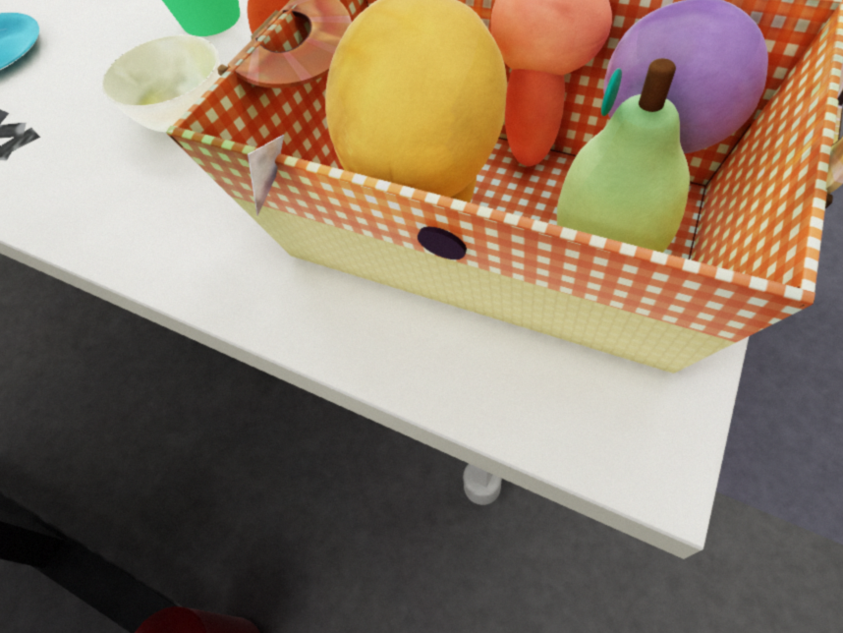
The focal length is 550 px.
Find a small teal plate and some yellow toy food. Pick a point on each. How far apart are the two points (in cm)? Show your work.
Small teal plate: pixel (8, 30), depth ~ 49.7 cm
Yellow toy food: pixel (395, 115), depth ~ 21.7 cm
Difference across the image ~ 40.8 cm
Depth difference = 49.7 - 21.7 = 28.0 cm
Total distance = sqrt(difference across the image**2 + depth difference**2) = sqrt(40.8**2 + 28.0**2) = 49.5 cm
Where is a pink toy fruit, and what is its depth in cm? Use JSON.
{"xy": [563, 6], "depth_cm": 26.0}
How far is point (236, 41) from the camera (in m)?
0.46
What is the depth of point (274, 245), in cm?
33.7
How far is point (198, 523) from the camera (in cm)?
103.0
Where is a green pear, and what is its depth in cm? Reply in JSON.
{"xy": [630, 177], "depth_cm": 23.5}
